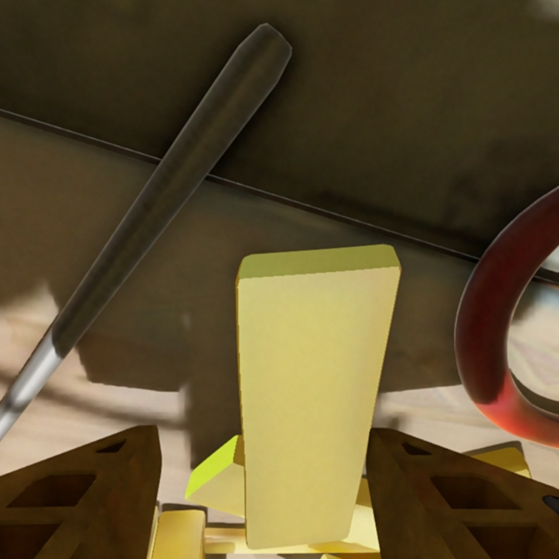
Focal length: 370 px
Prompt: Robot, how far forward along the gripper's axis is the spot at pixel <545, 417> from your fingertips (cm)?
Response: Roughly 0.9 cm.

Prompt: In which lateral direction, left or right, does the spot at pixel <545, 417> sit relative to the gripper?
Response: Right.

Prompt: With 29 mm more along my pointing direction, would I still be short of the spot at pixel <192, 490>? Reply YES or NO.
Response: NO.

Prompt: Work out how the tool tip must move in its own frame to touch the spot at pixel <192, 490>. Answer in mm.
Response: 23 mm to the left, 34 mm down, 16 mm forward.

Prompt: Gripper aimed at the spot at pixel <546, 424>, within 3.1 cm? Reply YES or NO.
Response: NO.

